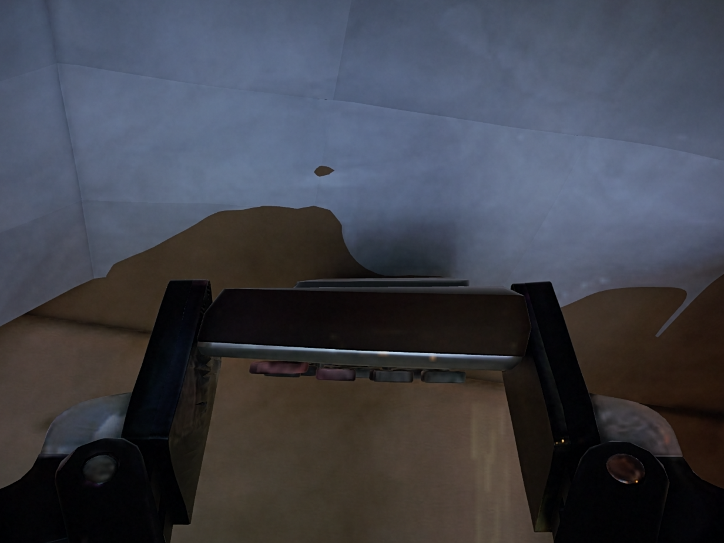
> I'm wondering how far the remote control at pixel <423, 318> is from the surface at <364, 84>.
approx. 4.1 inches
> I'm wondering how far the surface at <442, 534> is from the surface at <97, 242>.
approx. 6.6 inches
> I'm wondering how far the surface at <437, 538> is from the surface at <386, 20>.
approx. 8.1 inches
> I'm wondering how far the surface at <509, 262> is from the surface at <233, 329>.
approx. 6.7 inches
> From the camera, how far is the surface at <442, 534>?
approx. 12.9 inches
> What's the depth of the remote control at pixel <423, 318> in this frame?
approx. 5.0 inches
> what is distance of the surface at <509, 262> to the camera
approx. 11.2 inches
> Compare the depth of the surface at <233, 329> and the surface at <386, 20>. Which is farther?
the surface at <386, 20>
